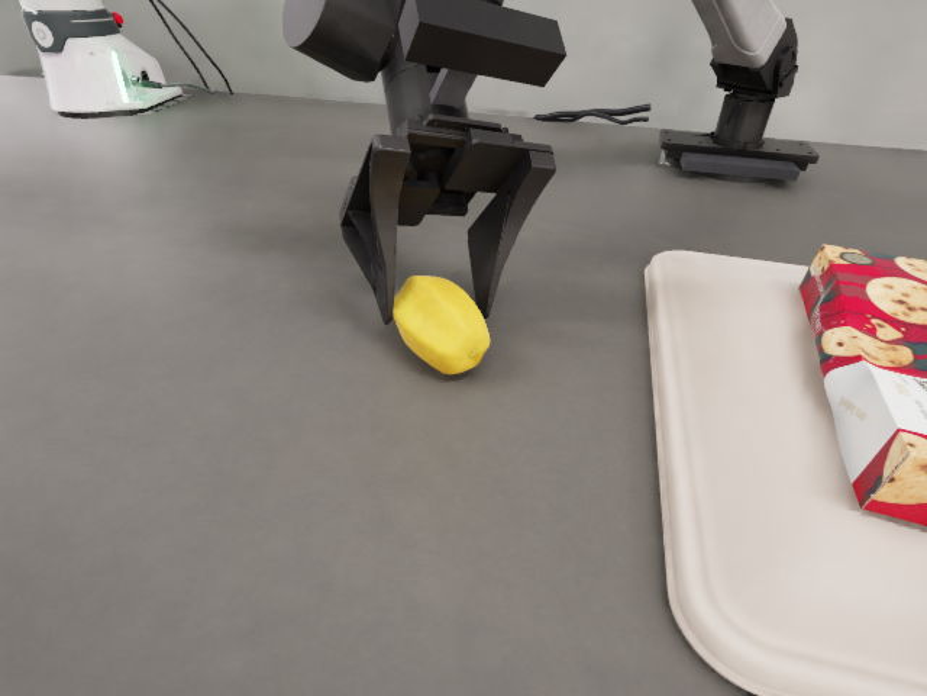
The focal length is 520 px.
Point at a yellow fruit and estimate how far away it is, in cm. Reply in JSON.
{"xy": [428, 332], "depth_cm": 32.8}
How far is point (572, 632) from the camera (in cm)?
21.6
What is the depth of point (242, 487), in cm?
27.1
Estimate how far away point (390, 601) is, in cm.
22.5
